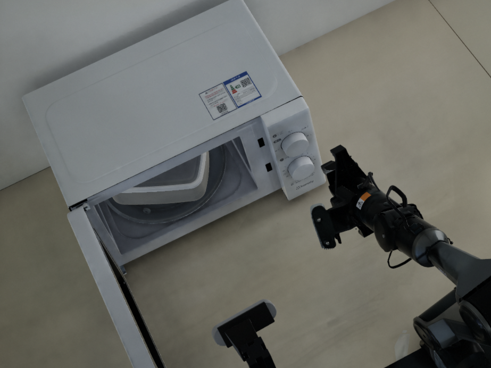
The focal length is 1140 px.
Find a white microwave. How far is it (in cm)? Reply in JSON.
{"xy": [227, 64], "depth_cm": 197.9}
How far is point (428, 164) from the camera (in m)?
2.103
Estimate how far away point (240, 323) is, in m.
1.465
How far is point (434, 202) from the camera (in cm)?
205.7
